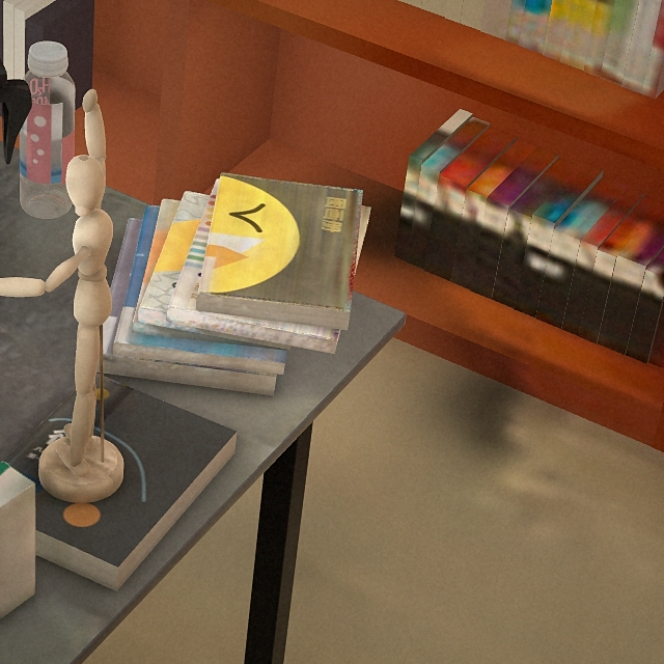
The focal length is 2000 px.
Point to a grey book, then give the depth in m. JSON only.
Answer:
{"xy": [256, 265], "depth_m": 1.931}

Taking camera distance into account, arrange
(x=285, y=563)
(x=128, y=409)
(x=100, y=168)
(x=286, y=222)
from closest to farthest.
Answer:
1. (x=100, y=168)
2. (x=128, y=409)
3. (x=286, y=222)
4. (x=285, y=563)

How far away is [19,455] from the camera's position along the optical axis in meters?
1.806

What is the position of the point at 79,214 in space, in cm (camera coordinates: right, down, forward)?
(-20.4, -9.5, 161.7)

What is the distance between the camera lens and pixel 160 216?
206.9 cm

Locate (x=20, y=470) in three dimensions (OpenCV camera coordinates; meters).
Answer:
(-0.279, 0.124, 1.790)

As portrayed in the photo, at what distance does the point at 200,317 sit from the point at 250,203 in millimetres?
165

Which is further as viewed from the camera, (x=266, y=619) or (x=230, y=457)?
(x=266, y=619)

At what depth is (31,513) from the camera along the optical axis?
1.644 meters

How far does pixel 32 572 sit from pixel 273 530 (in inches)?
21.20

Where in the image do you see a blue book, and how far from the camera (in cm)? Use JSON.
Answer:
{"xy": [138, 342], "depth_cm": 193.1}

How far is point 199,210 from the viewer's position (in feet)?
6.752

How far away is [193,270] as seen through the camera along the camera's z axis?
6.393 ft

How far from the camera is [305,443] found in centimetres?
213.1

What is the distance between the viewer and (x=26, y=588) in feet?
5.562

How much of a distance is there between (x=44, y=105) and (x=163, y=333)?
288 millimetres

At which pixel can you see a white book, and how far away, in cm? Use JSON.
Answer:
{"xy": [218, 323], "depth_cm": 190.0}

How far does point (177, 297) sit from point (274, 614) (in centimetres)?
50.8

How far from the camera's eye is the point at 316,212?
79.15 inches

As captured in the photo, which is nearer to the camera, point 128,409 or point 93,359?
point 93,359
